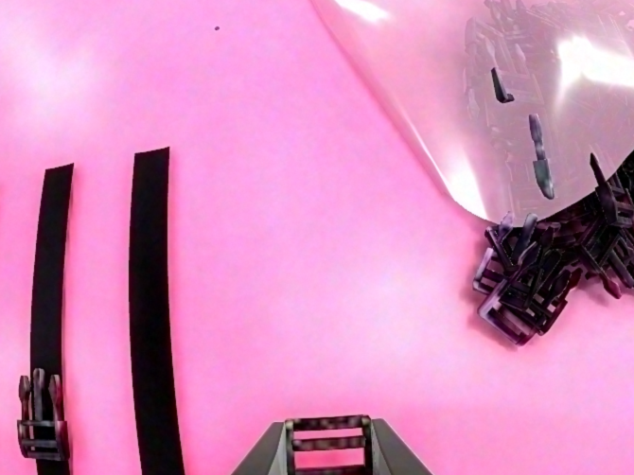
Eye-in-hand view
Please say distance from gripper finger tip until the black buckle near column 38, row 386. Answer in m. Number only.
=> 0.117
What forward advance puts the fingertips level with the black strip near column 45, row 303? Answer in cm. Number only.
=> 5.8
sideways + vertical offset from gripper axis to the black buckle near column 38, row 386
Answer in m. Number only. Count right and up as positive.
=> [-0.112, -0.016]
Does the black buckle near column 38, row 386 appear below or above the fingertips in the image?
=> above
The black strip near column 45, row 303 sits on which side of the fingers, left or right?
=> left
